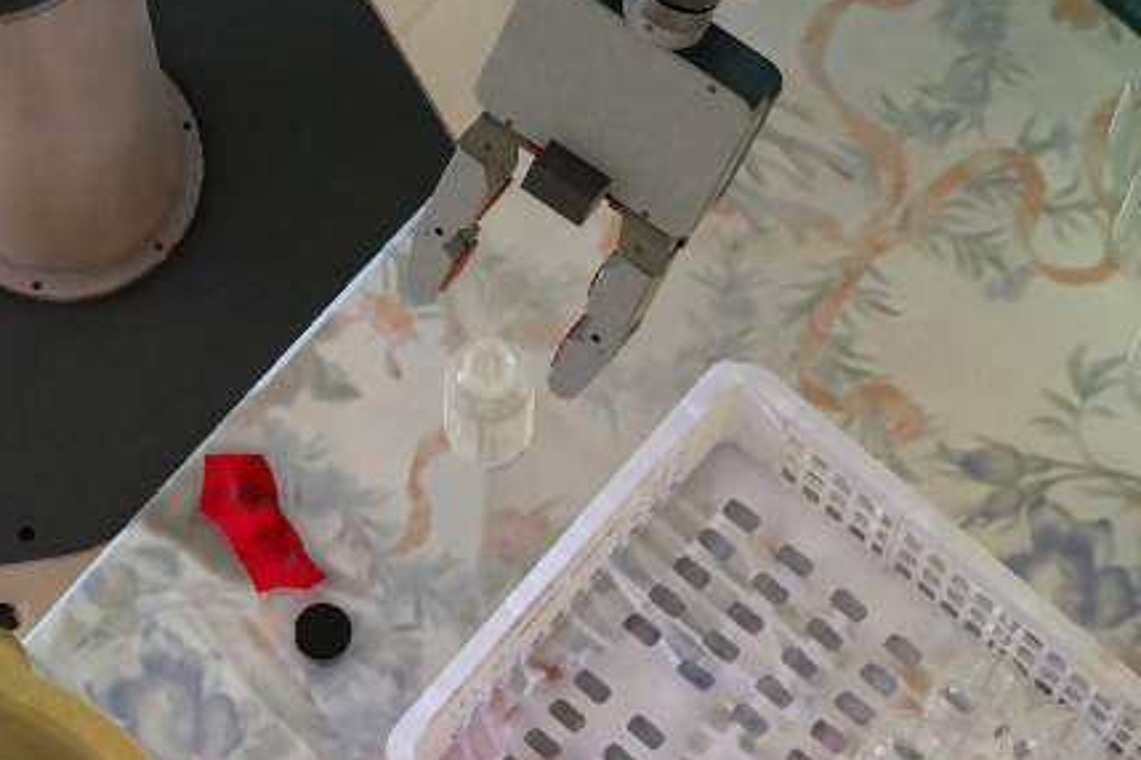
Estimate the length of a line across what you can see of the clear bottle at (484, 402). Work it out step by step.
True size ≈ 5.2 cm
Edge pixels: (444, 402), (533, 402)
Size in pixels = 533 - 444 = 89 px
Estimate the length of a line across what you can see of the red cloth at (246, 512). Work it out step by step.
True size ≈ 9.0 cm
Edge pixels: (216, 454), (285, 586)
Size in pixels = √((285 - 216)² + (586 - 454)²) = 149 px
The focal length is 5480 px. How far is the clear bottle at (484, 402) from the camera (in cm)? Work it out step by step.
Depth = focal length × true size / size in pixels = 5480 × 5.2 / 89 = 320.2 cm
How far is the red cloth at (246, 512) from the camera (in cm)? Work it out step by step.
Depth = focal length × true size / size in pixels = 5480 × 9.0 / 149 = 331.0 cm
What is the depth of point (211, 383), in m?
3.781
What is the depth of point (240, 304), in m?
3.794
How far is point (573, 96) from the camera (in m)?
2.951
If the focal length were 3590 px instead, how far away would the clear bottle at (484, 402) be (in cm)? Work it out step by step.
Depth = focal length × true size / size in pixels = 3590 × 5.2 / 89 = 209.8 cm
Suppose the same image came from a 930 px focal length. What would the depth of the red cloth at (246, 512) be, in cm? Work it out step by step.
Depth = focal length × true size / size in pixels = 930 × 9.0 / 149 = 56.2 cm
